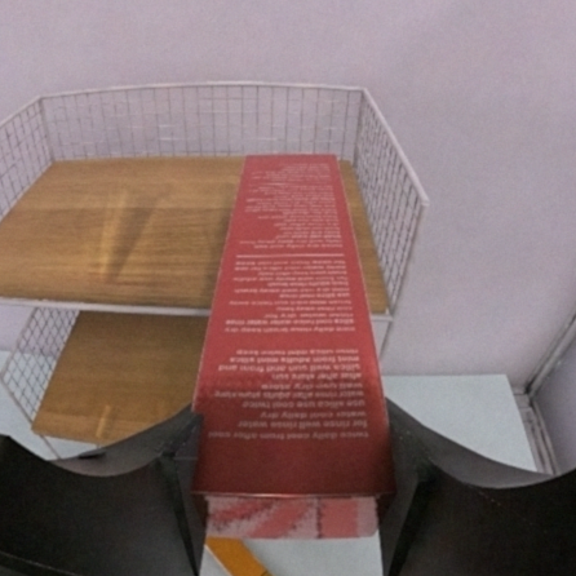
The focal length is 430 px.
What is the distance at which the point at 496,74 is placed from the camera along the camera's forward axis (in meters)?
0.380

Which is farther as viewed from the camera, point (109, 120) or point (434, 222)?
point (434, 222)

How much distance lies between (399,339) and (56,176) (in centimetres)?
52.7

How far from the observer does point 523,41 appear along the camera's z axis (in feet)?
1.155

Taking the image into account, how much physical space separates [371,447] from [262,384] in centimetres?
3.5

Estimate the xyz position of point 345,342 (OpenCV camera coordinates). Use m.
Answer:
(0.018, 0.017, 0.130)

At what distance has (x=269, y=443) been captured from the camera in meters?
0.105

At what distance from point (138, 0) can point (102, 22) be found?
45mm

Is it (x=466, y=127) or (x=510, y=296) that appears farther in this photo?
(x=510, y=296)

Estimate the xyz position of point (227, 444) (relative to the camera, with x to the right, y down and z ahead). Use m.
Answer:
(-0.015, 0.040, 0.104)

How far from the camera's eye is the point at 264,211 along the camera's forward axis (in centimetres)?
19.2

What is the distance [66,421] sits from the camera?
1.136ft

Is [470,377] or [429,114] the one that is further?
[470,377]

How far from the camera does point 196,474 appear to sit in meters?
0.098

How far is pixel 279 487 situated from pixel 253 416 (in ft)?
0.072

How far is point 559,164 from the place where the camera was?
0.444m

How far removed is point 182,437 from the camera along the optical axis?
0.092 metres
